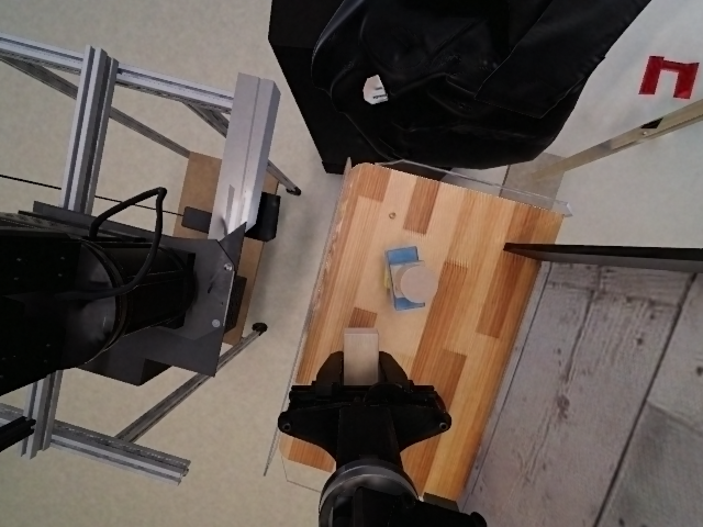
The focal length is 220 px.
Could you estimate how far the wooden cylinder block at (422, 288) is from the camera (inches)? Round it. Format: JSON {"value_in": 7}
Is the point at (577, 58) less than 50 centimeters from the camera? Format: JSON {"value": true}
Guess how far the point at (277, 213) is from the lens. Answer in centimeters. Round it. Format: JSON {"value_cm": 29}
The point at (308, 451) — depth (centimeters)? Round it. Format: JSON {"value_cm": 30}
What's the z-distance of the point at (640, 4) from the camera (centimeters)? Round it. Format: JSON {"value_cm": 24}
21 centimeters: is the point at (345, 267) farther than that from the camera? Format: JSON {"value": true}
